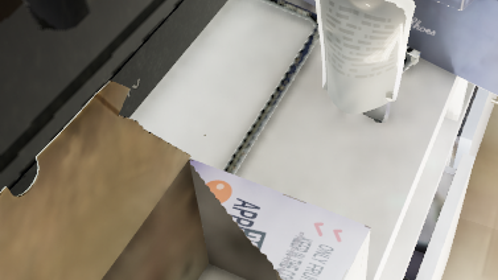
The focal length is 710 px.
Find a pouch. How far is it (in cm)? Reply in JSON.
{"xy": [366, 85], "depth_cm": 53.7}
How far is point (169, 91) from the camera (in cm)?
72.5
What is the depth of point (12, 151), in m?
0.515
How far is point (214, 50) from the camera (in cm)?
77.2
